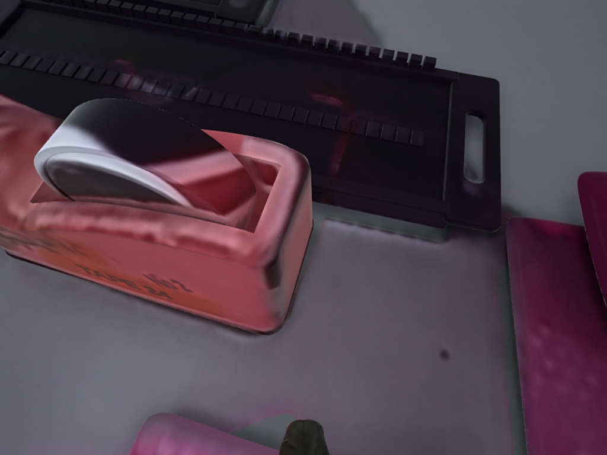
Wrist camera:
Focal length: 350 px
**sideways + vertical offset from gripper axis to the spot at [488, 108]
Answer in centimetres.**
14.2 cm right, 6.7 cm up

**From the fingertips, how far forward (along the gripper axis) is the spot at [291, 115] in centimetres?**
~22.1 cm

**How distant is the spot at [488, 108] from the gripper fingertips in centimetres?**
~27.5 cm

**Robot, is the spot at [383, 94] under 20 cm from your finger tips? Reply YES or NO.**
NO

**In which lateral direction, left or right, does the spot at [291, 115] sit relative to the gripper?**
Left

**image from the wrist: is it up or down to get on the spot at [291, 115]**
Up

